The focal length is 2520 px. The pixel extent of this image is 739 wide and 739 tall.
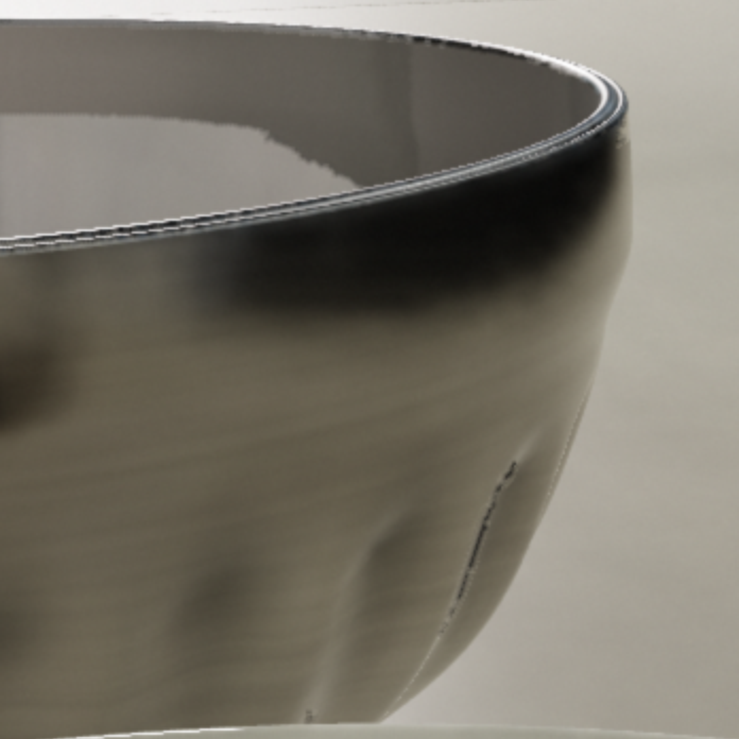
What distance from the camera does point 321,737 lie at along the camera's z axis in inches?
4.42

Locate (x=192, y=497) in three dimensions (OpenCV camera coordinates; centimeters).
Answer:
(-1.2, 0.9, 17.3)

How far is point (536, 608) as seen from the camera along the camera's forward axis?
29.5cm

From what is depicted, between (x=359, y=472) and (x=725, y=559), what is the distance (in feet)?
0.453

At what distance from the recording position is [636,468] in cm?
35.0

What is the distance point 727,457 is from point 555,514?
3.6cm

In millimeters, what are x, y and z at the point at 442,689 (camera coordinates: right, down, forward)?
(8, 34, 271)

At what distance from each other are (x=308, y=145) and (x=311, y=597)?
10.3cm

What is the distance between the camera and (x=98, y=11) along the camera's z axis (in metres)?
0.921

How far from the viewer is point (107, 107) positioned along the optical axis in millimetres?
288

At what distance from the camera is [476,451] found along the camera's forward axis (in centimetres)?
19.1

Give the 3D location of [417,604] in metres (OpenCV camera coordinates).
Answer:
(0.004, 0.018, 0.196)

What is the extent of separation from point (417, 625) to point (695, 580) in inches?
4.42

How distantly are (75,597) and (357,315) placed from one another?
0.027m

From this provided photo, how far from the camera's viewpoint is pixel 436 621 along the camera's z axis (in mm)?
199

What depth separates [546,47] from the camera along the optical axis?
79.9 centimetres

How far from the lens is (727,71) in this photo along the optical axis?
2.426ft
